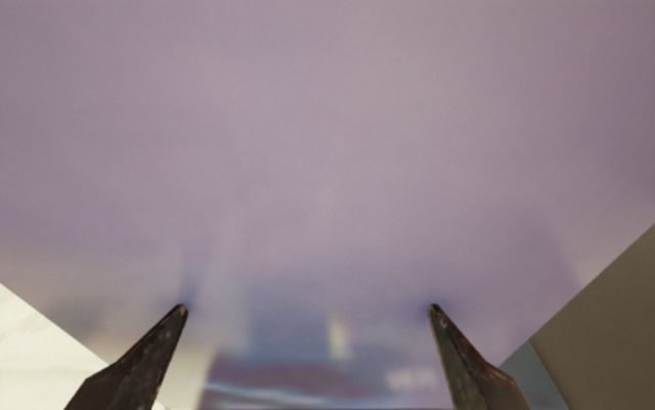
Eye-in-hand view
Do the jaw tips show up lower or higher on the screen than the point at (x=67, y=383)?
higher

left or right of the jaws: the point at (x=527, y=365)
right

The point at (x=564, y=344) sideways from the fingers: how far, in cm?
25.7 cm right

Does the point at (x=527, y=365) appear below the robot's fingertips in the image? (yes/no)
yes

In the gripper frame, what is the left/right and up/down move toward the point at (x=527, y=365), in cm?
19.9 cm right / 16.9 cm down

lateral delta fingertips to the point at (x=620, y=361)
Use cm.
30.3 cm right

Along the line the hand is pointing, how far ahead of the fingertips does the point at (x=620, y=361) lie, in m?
0.070 m

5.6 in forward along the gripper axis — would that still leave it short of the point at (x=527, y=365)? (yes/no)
no

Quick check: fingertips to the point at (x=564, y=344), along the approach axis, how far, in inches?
3.4 in

